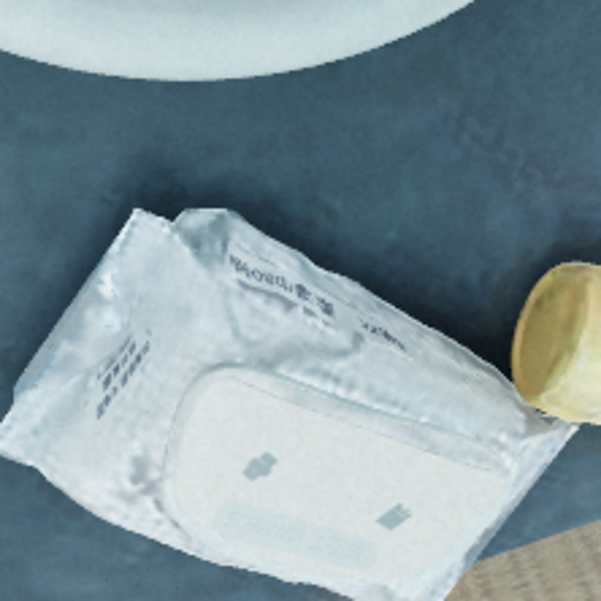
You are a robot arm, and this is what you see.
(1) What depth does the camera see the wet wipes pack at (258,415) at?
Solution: 15 inches
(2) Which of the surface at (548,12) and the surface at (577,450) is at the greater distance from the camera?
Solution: the surface at (577,450)
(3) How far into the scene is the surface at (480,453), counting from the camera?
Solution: 16 inches
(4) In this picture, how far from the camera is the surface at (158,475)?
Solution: 16 inches
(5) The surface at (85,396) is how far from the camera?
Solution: 17 inches
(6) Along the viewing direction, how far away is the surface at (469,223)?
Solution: 18 inches
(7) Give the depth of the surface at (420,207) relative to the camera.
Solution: 17 inches
